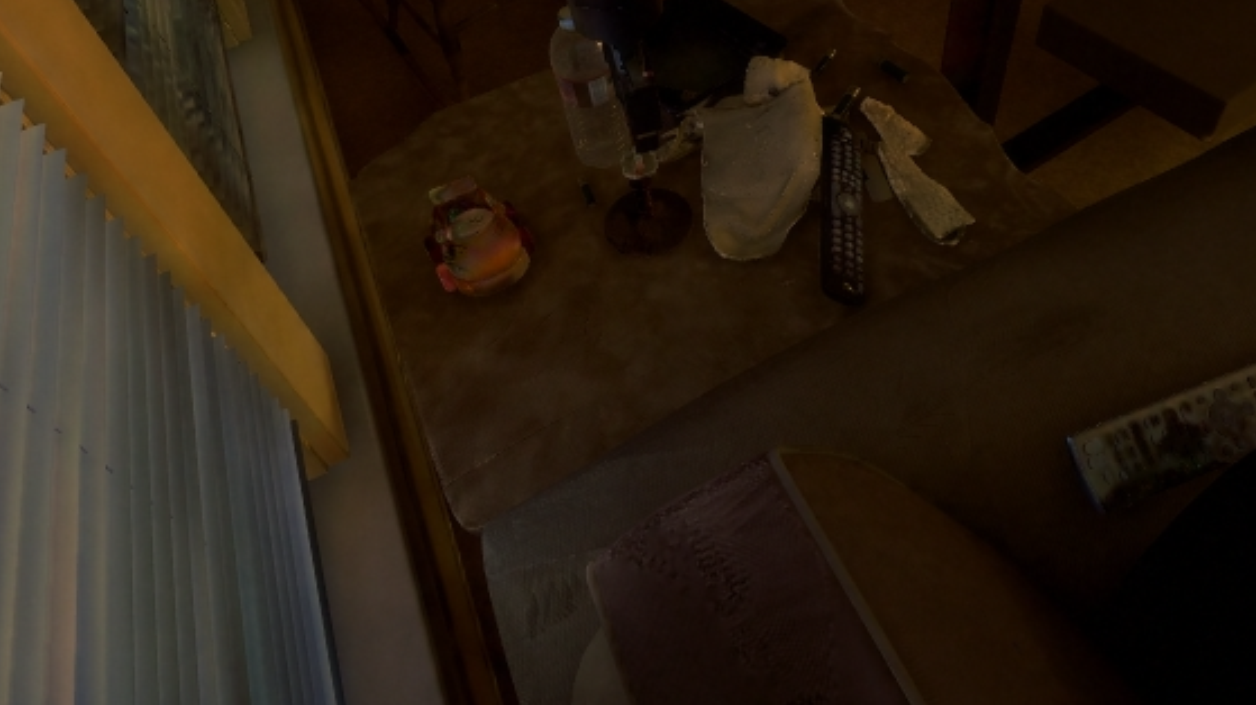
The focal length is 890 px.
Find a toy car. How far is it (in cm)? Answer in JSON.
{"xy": [466, 248], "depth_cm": 85.9}
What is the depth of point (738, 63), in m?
1.056
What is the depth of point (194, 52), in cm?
93.5
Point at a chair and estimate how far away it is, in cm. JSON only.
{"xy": [394, 1], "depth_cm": 205.7}
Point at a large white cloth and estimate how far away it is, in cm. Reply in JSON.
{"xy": [747, 167], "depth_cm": 89.8}
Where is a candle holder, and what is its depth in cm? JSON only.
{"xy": [634, 227], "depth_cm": 90.0}
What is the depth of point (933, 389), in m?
0.587
